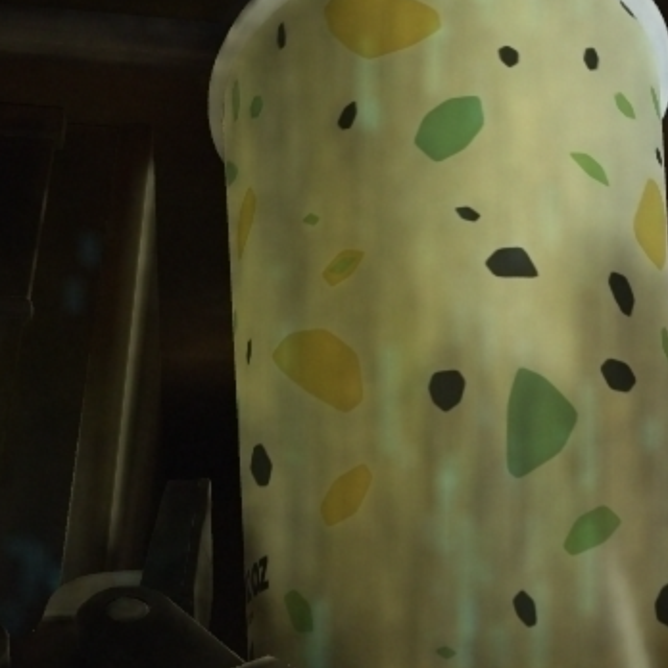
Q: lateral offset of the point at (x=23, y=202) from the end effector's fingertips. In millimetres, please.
75 left
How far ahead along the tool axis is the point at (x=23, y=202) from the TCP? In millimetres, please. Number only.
26
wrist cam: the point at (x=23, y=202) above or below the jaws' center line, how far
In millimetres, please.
51 up
